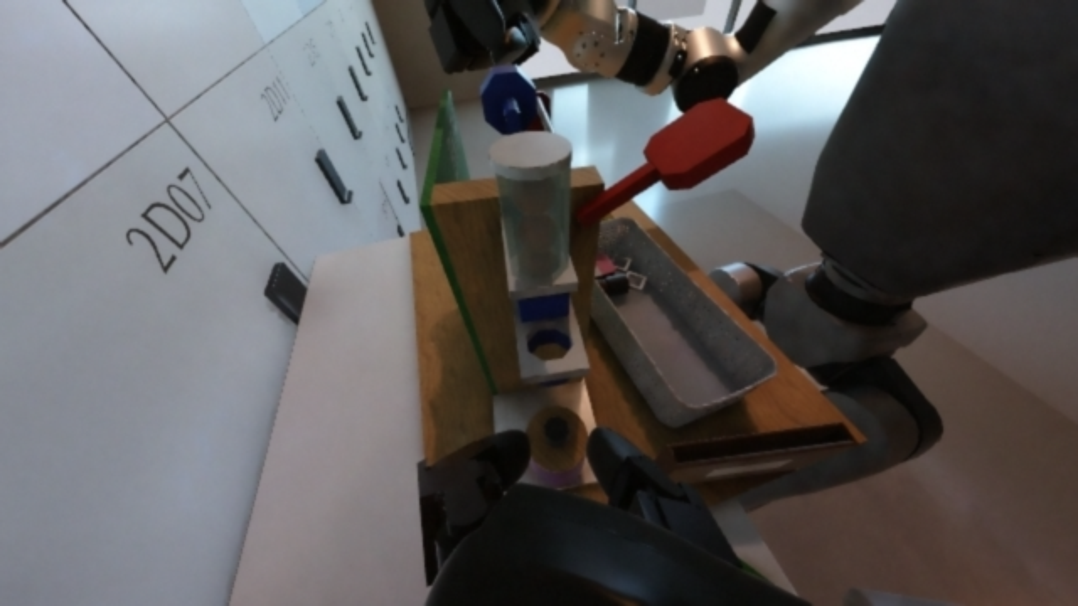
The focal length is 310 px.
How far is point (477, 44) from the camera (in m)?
0.26
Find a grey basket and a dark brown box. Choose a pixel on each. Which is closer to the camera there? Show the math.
Grey basket: pixel (666, 344), depth ≈ 34.7 cm
Dark brown box: pixel (763, 458), depth ≈ 21.6 cm
Depths: 21.6 < 34.7
Closer: dark brown box
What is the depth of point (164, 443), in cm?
22.8
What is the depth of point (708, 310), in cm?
31.9
